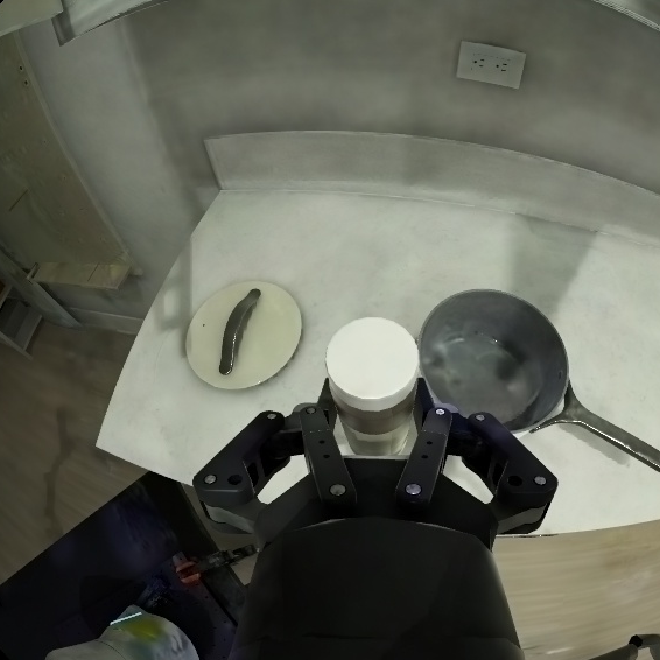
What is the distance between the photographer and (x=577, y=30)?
29.1 centimetres

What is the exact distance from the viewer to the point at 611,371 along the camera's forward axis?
0.440 meters

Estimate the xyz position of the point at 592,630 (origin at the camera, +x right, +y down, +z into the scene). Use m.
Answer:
(1.049, 1.315, 0.723)

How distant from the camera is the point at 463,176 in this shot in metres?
0.617

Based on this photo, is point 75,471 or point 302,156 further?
point 75,471

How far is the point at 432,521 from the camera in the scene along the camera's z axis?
0.095 metres

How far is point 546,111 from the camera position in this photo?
444mm

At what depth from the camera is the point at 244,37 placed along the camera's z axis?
1.501 ft

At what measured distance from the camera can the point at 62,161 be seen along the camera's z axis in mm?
747

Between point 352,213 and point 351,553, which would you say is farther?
point 352,213

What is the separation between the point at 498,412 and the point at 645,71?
0.671 m

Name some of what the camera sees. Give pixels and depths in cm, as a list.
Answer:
- pot (524, 355): 46.4 cm

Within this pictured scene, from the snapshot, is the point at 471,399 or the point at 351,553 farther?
the point at 471,399

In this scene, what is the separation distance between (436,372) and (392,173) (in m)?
0.432

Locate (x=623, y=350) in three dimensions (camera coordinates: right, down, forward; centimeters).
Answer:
(52.7, 4.0, 45.5)

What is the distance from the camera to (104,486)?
133.7 cm

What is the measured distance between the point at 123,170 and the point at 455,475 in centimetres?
107.3

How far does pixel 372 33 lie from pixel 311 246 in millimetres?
418
